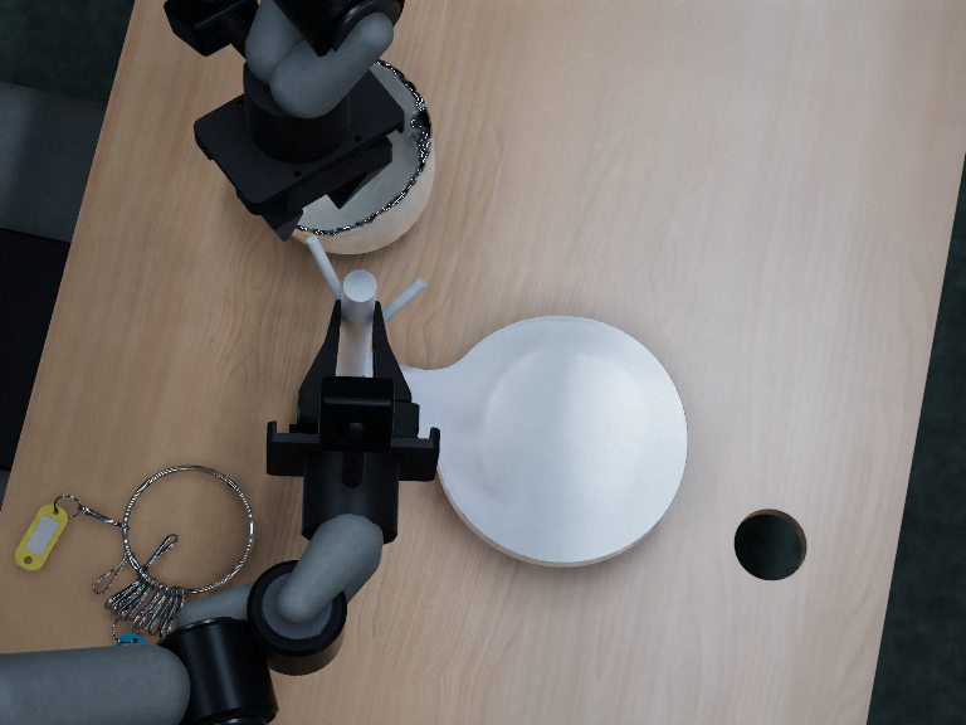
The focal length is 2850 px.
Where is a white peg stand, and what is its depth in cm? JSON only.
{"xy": [590, 462], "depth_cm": 191.3}
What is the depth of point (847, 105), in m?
2.033
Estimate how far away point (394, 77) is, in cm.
193.7
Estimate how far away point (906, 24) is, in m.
2.052
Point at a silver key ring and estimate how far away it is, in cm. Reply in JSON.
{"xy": [47, 525], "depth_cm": 191.9}
